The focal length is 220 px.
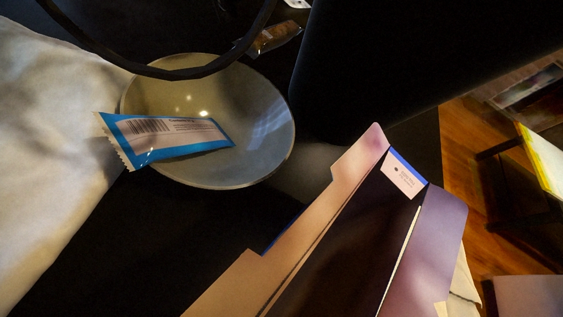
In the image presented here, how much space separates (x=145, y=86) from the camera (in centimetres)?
21.2

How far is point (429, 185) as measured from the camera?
0.502ft

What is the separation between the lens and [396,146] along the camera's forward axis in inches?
15.89

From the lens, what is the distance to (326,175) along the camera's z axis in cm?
31.0

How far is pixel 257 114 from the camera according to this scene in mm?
278

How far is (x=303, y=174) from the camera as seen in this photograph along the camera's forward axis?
0.296 metres

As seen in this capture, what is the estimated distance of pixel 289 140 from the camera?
9.41 inches

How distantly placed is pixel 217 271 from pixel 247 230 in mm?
47

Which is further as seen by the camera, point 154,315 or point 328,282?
point 154,315

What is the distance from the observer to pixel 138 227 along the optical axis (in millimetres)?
200

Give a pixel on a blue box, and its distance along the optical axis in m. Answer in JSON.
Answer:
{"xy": [304, 280], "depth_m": 0.191}

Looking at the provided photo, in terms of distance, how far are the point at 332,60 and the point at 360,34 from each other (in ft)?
0.133

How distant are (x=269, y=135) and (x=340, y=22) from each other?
13.6 centimetres

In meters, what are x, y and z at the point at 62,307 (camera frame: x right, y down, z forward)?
(-0.162, 0.110, 0.160)

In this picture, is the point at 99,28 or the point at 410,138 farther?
the point at 410,138

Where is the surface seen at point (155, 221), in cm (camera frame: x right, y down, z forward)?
(-12.0, 6.0, 20.7)

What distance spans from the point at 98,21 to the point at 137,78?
174 millimetres

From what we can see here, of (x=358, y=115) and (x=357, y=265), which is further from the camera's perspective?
(x=358, y=115)

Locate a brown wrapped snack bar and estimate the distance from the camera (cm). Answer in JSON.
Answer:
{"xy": [267, 42], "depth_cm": 36.9}
